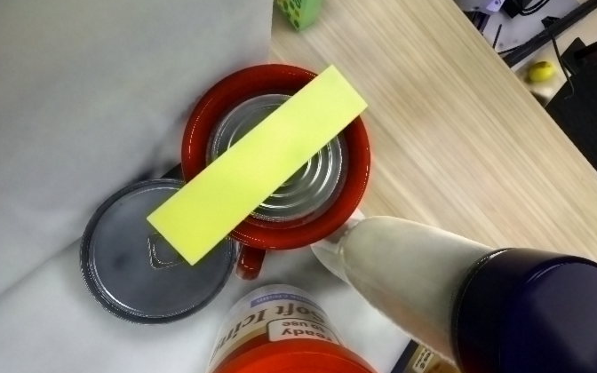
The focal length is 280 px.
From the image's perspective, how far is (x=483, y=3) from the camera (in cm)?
50.2

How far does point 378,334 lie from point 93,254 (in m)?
0.20

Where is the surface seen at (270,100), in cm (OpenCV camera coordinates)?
(-1.4, -4.5, 15.0)

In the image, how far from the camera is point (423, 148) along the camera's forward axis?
0.28 meters

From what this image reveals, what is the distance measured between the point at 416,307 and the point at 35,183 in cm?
14.4

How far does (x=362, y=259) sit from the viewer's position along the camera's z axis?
0.339 feet

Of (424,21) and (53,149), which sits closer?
(53,149)

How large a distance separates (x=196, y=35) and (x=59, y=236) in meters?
0.15

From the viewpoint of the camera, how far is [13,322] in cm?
19.1

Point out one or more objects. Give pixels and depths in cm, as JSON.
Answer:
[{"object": "yellow ball", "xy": [537, 73], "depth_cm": 56.4}, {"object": "flat can", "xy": [131, 187], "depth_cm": 17.6}]

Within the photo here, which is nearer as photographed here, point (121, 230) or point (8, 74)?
point (8, 74)

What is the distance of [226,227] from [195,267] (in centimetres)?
8.2

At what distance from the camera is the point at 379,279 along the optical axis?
0.10 meters

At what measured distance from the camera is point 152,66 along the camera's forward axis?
0.10 meters

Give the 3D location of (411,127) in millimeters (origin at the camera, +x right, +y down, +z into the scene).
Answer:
(117, -60, 281)

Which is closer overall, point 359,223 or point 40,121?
point 40,121

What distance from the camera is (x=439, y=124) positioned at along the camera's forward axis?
0.938ft

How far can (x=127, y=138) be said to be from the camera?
0.434 feet
